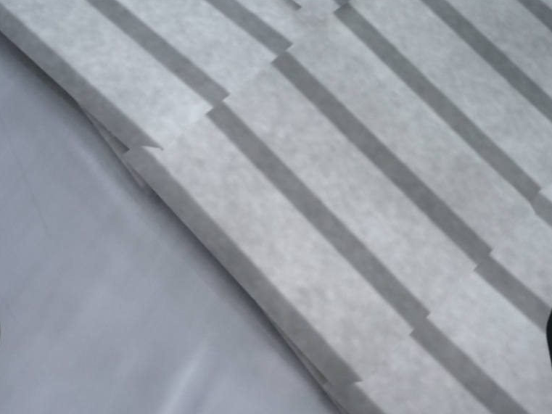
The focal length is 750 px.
The spot at (495, 288) is at a depth of 200 millimeters.
A straight line from the spot at (116, 323) to the spot at (537, 154) would be 129 millimeters long.
From the spot at (408, 72) to the spot at (495, 288) it is 68 millimeters.
The distance between the lens and the spot at (278, 319) is 194 millimeters.
The straight-line distance between the spot at (27, 11) and the spot at (278, 319) is 123 millimeters.
